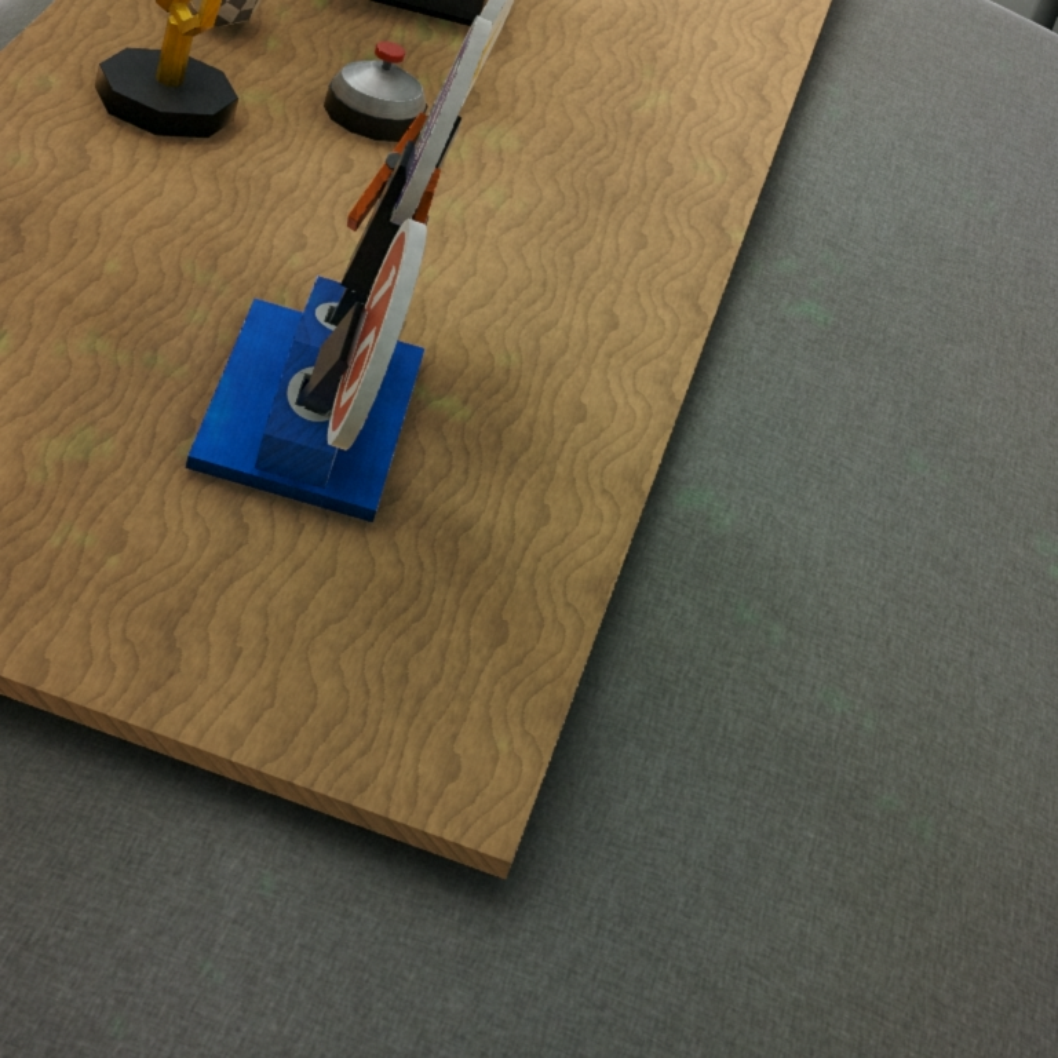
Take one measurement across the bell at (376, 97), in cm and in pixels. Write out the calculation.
True size: about 3.1 cm
Endpoints: (345, 129), (404, 70)
Size in pixels = sqrt((404 - 345)^2 + (129 - 70)^2) = 83 px
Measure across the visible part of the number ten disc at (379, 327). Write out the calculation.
True size: about 6.0 cm
Endpoints: (340, 447), (415, 221)
Size in pixels = sqrt((415 - 340)^2 + (447 - 221)^2) = 238 px
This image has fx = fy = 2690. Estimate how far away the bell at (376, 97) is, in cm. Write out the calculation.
Depth = focal length * true size / size in pixels = 2690 * 3.1 / 83 = 100.5 cm
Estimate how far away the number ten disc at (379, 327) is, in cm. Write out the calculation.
Depth = focal length * true size / size in pixels = 2690 * 6.0 / 238 = 67.8 cm
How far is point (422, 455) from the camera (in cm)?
81.0
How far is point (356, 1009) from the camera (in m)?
0.641
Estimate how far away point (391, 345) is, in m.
0.669
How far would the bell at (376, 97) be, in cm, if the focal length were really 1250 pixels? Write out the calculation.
Depth = focal length * true size / size in pixels = 1250 * 3.1 / 83 = 46.7 cm
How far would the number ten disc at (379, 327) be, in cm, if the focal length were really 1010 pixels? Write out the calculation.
Depth = focal length * true size / size in pixels = 1010 * 6.0 / 238 = 25.5 cm
